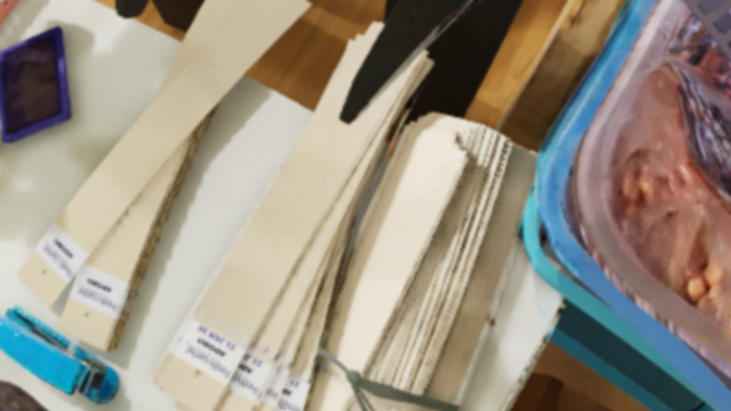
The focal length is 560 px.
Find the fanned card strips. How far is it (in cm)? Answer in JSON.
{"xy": [251, 261], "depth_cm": 40.9}
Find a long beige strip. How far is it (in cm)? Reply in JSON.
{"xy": [141, 164], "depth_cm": 42.7}
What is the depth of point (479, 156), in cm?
42.6
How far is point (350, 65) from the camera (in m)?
0.432
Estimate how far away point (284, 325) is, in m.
0.407
